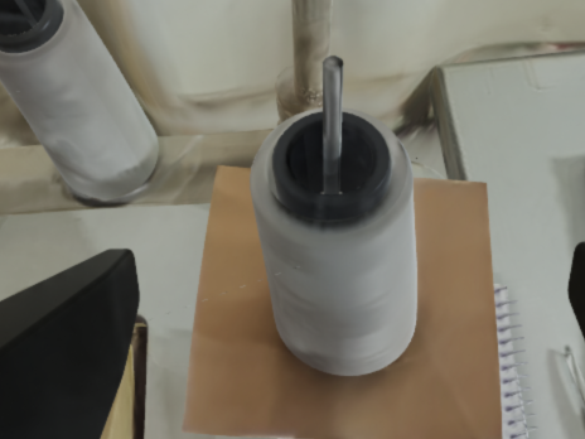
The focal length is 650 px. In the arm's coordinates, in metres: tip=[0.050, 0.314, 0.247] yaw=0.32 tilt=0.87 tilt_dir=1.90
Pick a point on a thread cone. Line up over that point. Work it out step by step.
Thread cone: pixel (347, 232)
Where the gripper would land: (332, 418)
Error right in the picture ~ 0.002 m
Error up in the picture ~ 0.027 m
Picture right, in the arm's axes = (cos(yaw), sin(yaw)) = (cos(0.32), sin(0.32)) = (0.949, 0.315)
Picture up, in the arm's axes = (-sin(yaw), cos(yaw)) = (-0.315, 0.949)
Move = error right * picture right + error up * picture up = 0.002 * (0.949, 0.315) + 0.027 * (-0.315, 0.949) = (-0.007, 0.026) m
New position = tip + move = (0.050, 0.314) + (-0.007, 0.026) = (0.043, 0.340) m
Distance to move = sqrt((-0.007)**2 + 0.026**2) = 0.027 m
Lined up before the move (within 0.02 m)? 0.027 >= 0.02, so no
